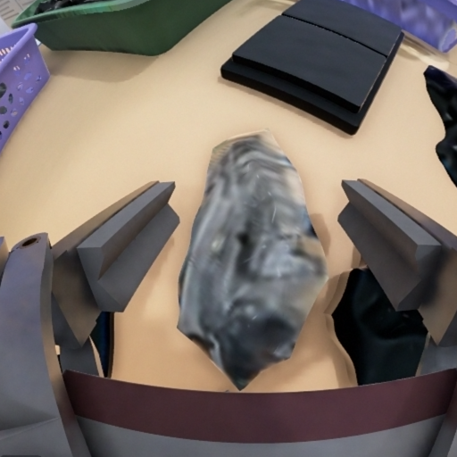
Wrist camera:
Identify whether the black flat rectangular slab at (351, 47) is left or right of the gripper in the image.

right

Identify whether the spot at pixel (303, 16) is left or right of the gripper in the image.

right

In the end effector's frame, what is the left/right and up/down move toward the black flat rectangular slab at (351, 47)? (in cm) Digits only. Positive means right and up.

6.6, 9.5

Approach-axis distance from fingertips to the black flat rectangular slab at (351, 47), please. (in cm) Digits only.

7.3

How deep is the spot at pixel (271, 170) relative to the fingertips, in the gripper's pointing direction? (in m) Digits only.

0.011

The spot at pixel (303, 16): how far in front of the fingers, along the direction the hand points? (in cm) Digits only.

9.8

